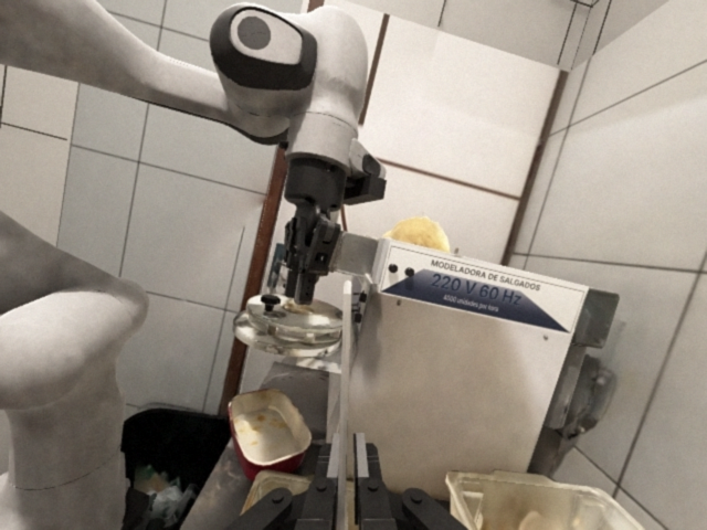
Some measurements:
Q1. Which is more close to camera, the spot at pixel (675, 413) or the spot at pixel (84, 14)?
A1. the spot at pixel (84, 14)

Q2. Is the spot at pixel (49, 411) further away from the camera than the spot at pixel (668, 125)? Reply YES or NO.
A2. NO

Q3. I want the depth gap: how far behind the spot at pixel (517, 428) is the spot at pixel (369, 112)?
A3. about 46.4 cm

Q4. Give me the direct distance from the spot at pixel (84, 14) to the spot at pixel (675, 413).
A4. about 106.2 cm

Q5. Would the spot at pixel (225, 285) be more than 230 cm from the camera in this shot? Reply YES or NO.
A5. NO

